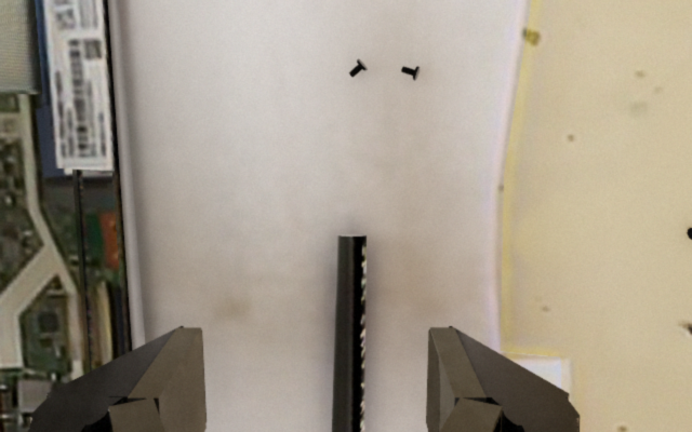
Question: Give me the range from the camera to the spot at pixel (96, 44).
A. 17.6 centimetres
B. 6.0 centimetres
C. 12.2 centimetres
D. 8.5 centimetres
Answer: A

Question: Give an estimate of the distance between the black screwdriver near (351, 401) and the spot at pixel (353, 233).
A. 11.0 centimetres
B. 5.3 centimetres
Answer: B

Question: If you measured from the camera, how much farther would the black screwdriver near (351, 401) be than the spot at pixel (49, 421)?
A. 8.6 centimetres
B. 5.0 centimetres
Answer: A

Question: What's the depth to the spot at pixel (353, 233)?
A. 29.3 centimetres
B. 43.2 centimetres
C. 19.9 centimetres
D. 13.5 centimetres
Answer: C

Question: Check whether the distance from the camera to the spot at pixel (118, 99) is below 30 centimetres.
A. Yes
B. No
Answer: A

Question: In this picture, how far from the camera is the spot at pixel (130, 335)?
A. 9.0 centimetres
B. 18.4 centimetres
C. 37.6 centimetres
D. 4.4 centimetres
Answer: B

